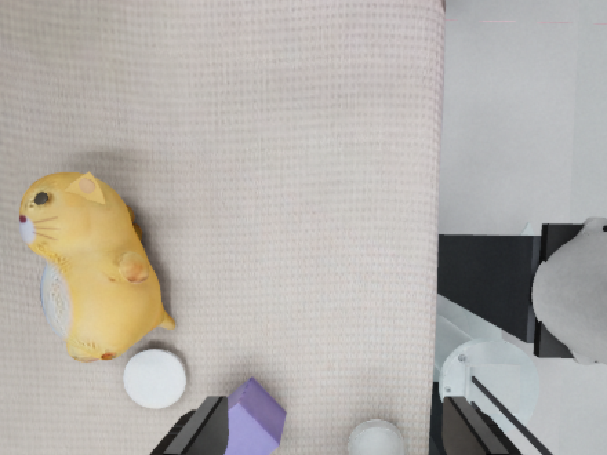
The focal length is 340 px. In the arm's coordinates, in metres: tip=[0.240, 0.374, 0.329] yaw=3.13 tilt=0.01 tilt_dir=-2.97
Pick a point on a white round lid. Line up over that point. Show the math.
White round lid: at (166, 377)
Where the gripper would land: (331, 290)
Error right in the image ~ -0.208 m
Error up in the image ~ -0.105 m
Image right, in the arm's axes = (cos(yaw), sin(yaw)) = (cos(3.13), sin(3.13)) = (-1.000, 0.012)
Image up, in the arm's axes = (-sin(yaw), cos(yaw)) = (-0.012, -1.000)
Move = error right * image right + error up * image up = -0.208 * (-1.000, 0.012) + (-0.105) * (-0.012, -1.000) = (0.209, 0.103) m
Goal = tip + move = (0.240, 0.374) + (0.209, 0.103) = (0.449, 0.477) m
Length of the move = sqrt(0.209**2 + 0.103**2) = 0.233 m
Lined up before moving (within 0.02 m)? 0.233 >= 0.02, so no
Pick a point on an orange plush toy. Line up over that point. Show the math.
Orange plush toy: at (95, 299)
Where the gripper would land: (331, 290)
Error right in the image ~ -0.229 m
Error up in the image ~ 0.009 m, after correcting for the viewing angle (in raw pixels, the point is below the landing spot)
Image right, in the arm's axes = (cos(yaw), sin(yaw)) = (cos(3.13), sin(3.13)) = (-1.000, 0.012)
Image up, in the arm's axes = (-sin(yaw), cos(yaw)) = (-0.012, -1.000)
Move = error right * image right + error up * image up = -0.229 * (-1.000, 0.012) + 0.009 * (-0.012, -1.000) = (0.229, -0.012) m
Goal = tip + move = (0.240, 0.374) + (0.229, -0.012) = (0.469, 0.362) m
Length of the move = sqrt(0.229**2 + (-0.012)**2) = 0.229 m
Lined up before moving (within 0.02 m)? 0.229 >= 0.02, so no
